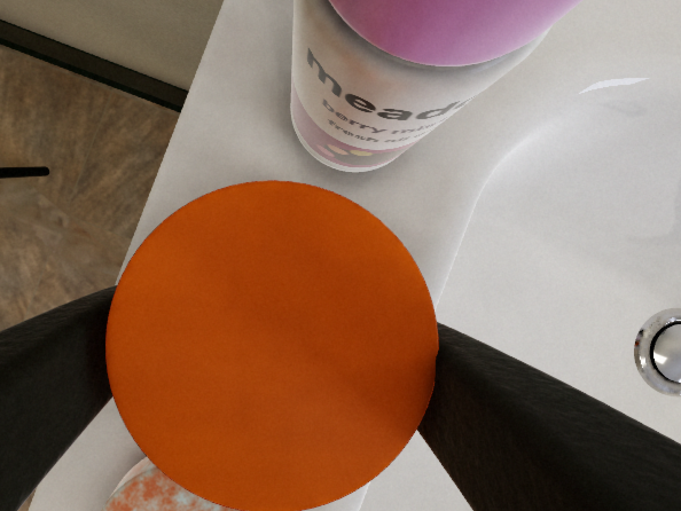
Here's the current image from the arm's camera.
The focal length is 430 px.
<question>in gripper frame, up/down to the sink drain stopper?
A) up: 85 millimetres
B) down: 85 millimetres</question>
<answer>B</answer>
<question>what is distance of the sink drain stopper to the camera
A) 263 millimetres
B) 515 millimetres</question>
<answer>A</answer>
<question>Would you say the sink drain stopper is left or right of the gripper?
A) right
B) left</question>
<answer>A</answer>
